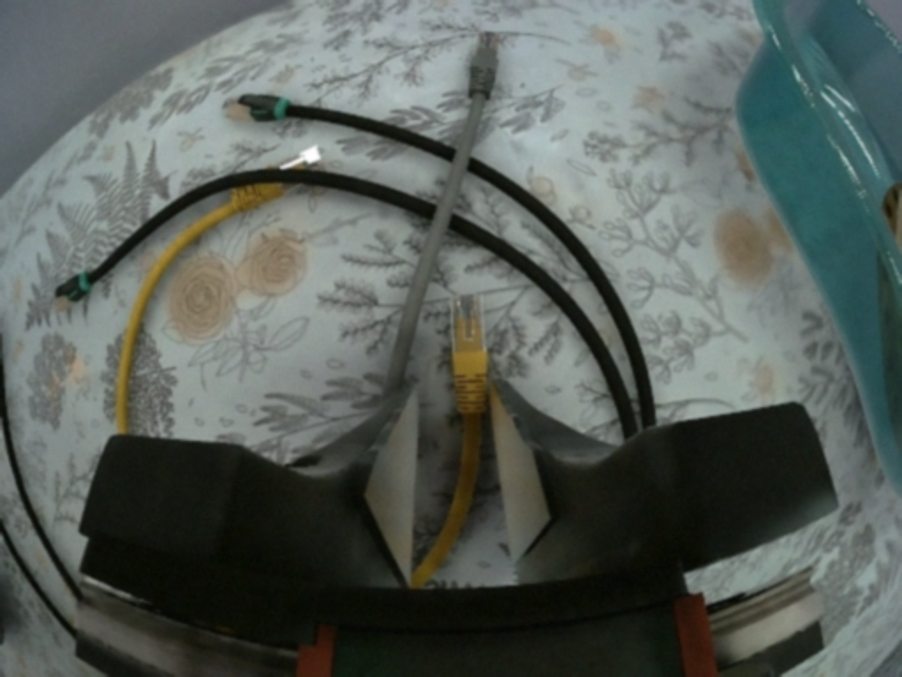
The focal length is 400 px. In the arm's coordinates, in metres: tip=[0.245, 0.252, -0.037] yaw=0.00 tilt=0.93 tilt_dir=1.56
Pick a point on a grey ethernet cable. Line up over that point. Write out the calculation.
Grey ethernet cable: at (434, 244)
Where the gripper would land: (452, 370)
Error right in the picture ~ -0.003 m
Error up in the picture ~ 0.045 m
Picture right, in the arm's axes = (cos(yaw), sin(yaw)) = (cos(0.00), sin(0.00)) = (1.000, 0.000)
Picture up, in the arm's axes = (-sin(yaw), cos(yaw)) = (0.000, 1.000)
Move = error right * picture right + error up * picture up = -0.003 * (1.000, 0.000) + 0.045 * (0.000, 1.000) = (-0.003, 0.045) m
Target = tip + move = (0.245, 0.252) + (-0.003, 0.045) = (0.242, 0.297) m
Distance to move = sqrt((-0.003)**2 + 0.045**2) = 0.045 m
Lined up to begin with (within 0.02 m)? 0.045 >= 0.02, so no
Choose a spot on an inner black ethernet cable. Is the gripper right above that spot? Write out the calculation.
Inner black ethernet cable: at (319, 177)
Where the gripper would land: (452, 370)
Error right in the picture ~ -0.048 m
Error up in the picture ~ 0.079 m
Picture right, in the arm's axes = (cos(yaw), sin(yaw)) = (cos(0.00), sin(0.00)) = (1.000, 0.000)
Picture up, in the arm's axes = (-sin(yaw), cos(yaw)) = (0.000, 1.000)
Move = error right * picture right + error up * picture up = -0.048 * (1.000, 0.000) + 0.079 * (0.000, 1.000) = (-0.048, 0.079) m
Target = tip + move = (0.245, 0.252) + (-0.048, 0.079) = (0.197, 0.331) m
Distance to move = sqrt((-0.048)**2 + 0.079**2) = 0.092 m
Lined up (within 0.02 m)? 0.092 >= 0.02, so no
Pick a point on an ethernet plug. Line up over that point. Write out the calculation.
Ethernet plug: at (236, 110)
Where the gripper would land: (452, 370)
Error right in the picture ~ -0.099 m
Error up in the picture ~ 0.132 m
Picture right, in the arm's axes = (cos(yaw), sin(yaw)) = (cos(0.00), sin(0.00)) = (1.000, 0.000)
Picture up, in the arm's axes = (-sin(yaw), cos(yaw)) = (0.000, 1.000)
Move = error right * picture right + error up * picture up = -0.099 * (1.000, 0.000) + 0.132 * (0.000, 1.000) = (-0.099, 0.132) m
Target = tip + move = (0.245, 0.252) + (-0.099, 0.132) = (0.146, 0.384) m
Distance to move = sqrt((-0.099)**2 + 0.132**2) = 0.165 m
Lined up to begin with (within 0.02 m)? 0.165 >= 0.02, so no
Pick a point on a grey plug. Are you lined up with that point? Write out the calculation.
Grey plug: at (485, 80)
Where the gripper would land: (452, 370)
Error right in the picture ~ 0.023 m
Error up in the picture ~ 0.128 m
Picture right, in the arm's axes = (cos(yaw), sin(yaw)) = (cos(0.00), sin(0.00)) = (1.000, 0.000)
Picture up, in the arm's axes = (-sin(yaw), cos(yaw)) = (0.000, 1.000)
Move = error right * picture right + error up * picture up = 0.023 * (1.000, 0.000) + 0.128 * (0.000, 1.000) = (0.023, 0.128) m
Target = tip + move = (0.245, 0.252) + (0.023, 0.128) = (0.268, 0.380) m
Distance to move = sqrt(0.023**2 + 0.128**2) = 0.130 m
Lined up (within 0.02 m)? 0.130 >= 0.02, so no
